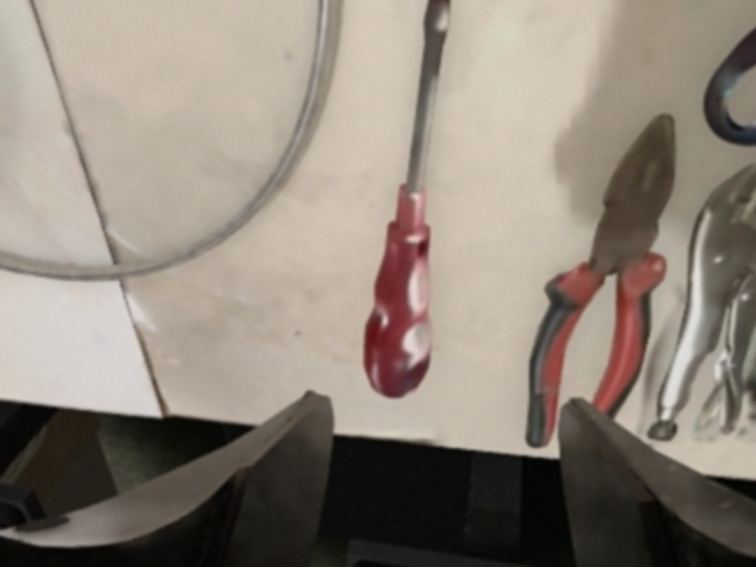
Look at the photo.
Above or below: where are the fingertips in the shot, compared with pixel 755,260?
In the shot, the fingertips are below pixel 755,260.
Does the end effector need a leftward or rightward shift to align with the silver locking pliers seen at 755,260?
Right.
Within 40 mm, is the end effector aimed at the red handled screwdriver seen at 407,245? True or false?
False
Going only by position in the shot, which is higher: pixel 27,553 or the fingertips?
The fingertips are higher in the shot.
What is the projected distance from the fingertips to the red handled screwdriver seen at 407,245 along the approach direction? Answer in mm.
Approximately 140 mm.
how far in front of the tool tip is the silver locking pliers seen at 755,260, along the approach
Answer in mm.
Estimated 136 mm.
